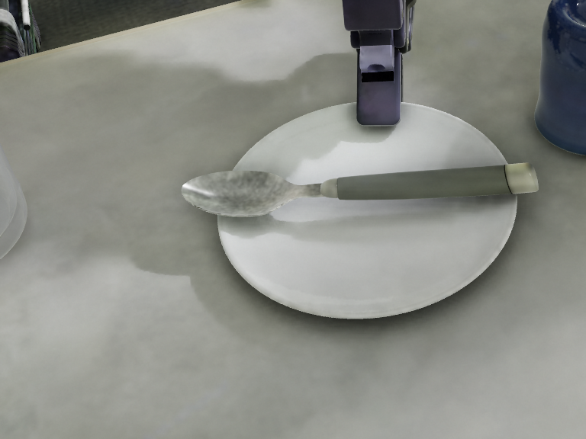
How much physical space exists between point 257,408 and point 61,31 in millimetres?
1208

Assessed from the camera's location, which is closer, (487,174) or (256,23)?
(487,174)

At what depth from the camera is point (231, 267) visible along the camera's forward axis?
449 mm

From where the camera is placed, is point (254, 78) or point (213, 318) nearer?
point (213, 318)

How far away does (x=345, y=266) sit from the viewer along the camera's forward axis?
43.1 centimetres

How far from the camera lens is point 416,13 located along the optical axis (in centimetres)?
58.3

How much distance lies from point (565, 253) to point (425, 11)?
216 millimetres

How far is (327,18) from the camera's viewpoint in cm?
59.3

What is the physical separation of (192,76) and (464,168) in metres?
0.199

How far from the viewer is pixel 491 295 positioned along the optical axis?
0.415m

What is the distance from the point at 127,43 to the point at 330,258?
24.4cm

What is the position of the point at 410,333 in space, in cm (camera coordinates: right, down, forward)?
(5.0, 4.9, 40.6)

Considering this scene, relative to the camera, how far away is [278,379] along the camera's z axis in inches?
15.68

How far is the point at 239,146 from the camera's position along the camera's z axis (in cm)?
51.3

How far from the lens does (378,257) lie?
432 mm

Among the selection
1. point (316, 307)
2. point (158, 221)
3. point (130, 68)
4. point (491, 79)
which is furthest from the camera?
point (130, 68)

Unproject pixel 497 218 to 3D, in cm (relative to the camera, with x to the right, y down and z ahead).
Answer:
(9.2, -0.1, 42.9)
